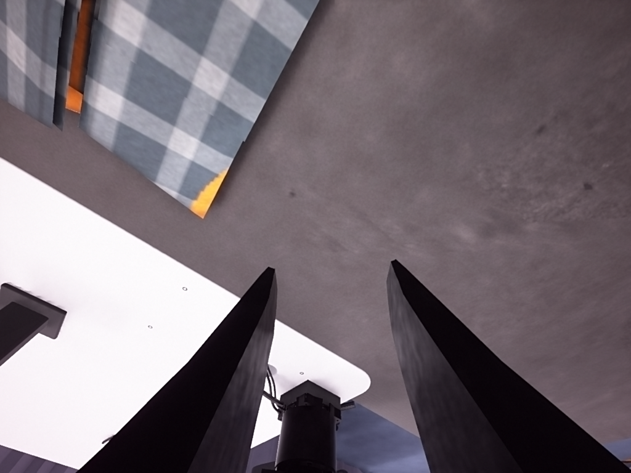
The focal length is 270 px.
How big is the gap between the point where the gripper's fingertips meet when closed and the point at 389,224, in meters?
0.11

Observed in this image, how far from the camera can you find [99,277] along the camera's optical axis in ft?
0.81

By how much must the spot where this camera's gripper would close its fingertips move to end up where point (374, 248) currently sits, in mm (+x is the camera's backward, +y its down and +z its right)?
(-112, -6, 39)

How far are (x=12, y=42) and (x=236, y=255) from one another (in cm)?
16.0

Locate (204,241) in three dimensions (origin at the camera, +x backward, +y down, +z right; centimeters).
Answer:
(-21.4, 0.4, -8.9)

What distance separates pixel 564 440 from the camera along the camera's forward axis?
0.138 feet

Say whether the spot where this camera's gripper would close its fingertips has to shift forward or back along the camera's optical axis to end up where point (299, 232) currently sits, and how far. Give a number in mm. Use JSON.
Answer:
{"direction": "forward", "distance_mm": 110}

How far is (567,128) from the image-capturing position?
0.15 meters

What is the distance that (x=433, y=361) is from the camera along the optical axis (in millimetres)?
60

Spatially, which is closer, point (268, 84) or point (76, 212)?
point (268, 84)

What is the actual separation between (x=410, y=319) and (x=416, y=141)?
0.12m

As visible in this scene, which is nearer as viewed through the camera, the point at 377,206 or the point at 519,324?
the point at 377,206

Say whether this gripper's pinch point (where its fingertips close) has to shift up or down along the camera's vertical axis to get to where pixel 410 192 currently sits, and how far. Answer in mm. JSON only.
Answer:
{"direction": "up", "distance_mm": 44}

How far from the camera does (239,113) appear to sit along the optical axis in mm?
143

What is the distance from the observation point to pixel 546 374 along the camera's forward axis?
0.868 ft

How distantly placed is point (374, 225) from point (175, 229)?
155 millimetres

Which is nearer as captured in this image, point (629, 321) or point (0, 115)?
point (0, 115)

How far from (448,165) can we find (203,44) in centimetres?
14.8

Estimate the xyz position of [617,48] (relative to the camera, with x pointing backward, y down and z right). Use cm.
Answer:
(-12.8, -9.1, 14.6)

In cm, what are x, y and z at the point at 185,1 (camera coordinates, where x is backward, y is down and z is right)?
(-11.6, -10.2, -5.6)

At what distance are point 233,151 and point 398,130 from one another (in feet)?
0.32

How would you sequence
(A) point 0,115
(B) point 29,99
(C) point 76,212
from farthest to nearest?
(C) point 76,212, (A) point 0,115, (B) point 29,99

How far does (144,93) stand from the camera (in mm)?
136

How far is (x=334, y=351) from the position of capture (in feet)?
0.91

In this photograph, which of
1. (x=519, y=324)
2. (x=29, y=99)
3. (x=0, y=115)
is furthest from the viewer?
(x=519, y=324)

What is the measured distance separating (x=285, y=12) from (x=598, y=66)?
0.510 feet

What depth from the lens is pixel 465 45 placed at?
133mm
